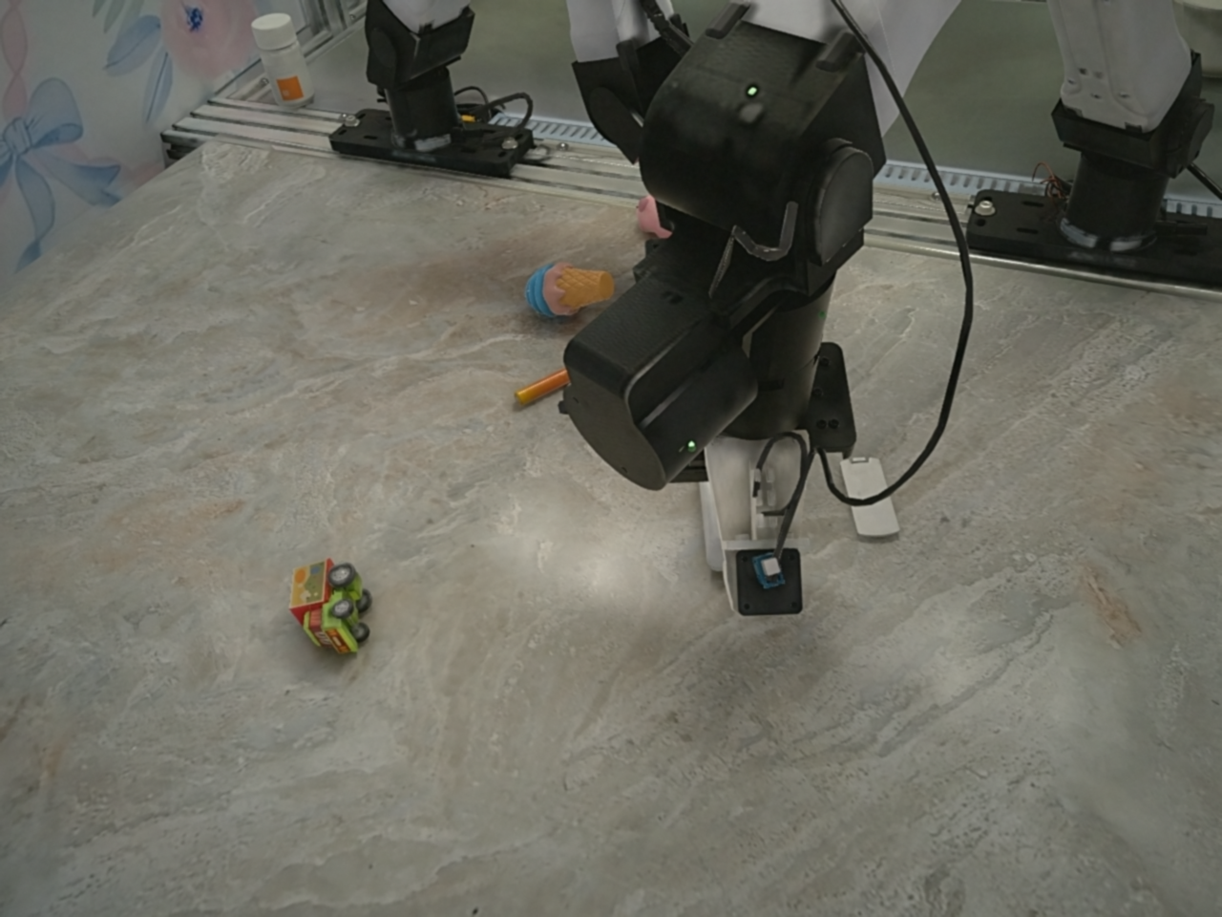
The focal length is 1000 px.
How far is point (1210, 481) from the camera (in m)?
0.601
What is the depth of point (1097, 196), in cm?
73.1
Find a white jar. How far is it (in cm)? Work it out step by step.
Pixel: (287, 83)
Endpoints: (279, 48), (298, 106)
Size in pixels = √((298 - 279)² + (106 - 48)²) = 61 px
Real size ≈ 6.1 cm
Depth = focal length · real size / size in pixels = 1000 · 6.1 / 61 = 100.0 cm
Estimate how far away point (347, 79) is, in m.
1.122
